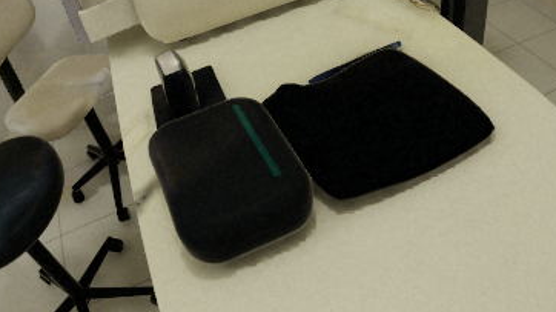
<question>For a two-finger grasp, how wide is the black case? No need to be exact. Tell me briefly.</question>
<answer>The black case: about 13 cm.</answer>
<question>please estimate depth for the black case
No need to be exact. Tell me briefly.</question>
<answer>45 cm.</answer>
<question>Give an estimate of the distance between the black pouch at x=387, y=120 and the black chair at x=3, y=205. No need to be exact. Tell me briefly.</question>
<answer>Approximately 80 cm.</answer>
